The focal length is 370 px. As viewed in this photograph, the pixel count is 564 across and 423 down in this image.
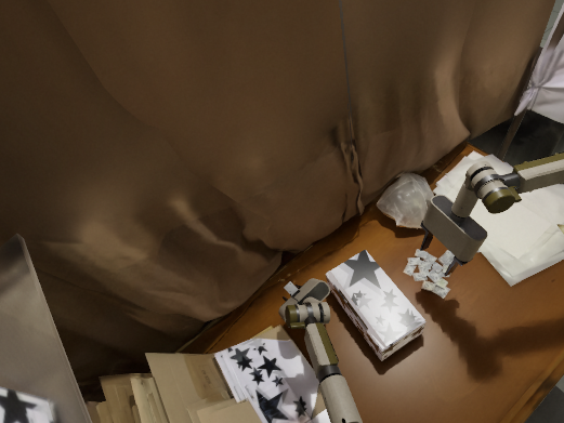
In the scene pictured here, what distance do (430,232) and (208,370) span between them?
71.2 cm

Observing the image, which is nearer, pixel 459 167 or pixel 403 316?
pixel 403 316

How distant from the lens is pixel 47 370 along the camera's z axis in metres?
0.46

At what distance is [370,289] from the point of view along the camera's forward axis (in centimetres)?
105.3

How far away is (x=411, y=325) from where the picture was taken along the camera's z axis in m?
0.97

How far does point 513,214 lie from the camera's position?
1.18 metres

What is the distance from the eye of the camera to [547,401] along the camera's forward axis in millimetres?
1188

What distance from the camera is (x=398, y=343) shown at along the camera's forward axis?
98.1 centimetres

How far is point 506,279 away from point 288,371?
708 millimetres

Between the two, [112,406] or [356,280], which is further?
[356,280]

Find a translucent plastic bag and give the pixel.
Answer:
[405, 209]

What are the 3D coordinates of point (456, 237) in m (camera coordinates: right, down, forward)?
(0.400, 0.061, 0.821)

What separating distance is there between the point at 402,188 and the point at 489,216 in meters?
0.31

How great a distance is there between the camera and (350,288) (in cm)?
106.9

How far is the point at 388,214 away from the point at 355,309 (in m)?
0.37

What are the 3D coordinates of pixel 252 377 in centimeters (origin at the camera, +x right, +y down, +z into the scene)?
(-7.7, 46.3, 102.8)

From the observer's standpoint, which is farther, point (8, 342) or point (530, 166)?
point (530, 166)

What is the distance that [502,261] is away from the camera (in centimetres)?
111.2
